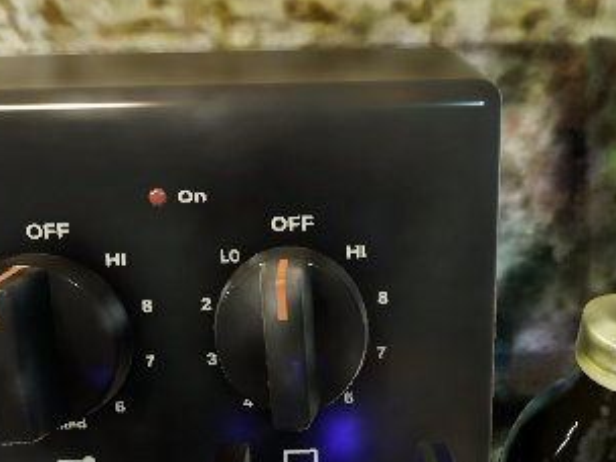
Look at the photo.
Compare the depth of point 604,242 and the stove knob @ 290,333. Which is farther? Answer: point 604,242
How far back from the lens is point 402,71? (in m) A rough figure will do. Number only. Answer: 0.20
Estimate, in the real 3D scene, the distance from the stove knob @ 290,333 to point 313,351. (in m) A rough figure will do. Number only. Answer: 0.02
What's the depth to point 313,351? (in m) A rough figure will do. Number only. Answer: 0.18
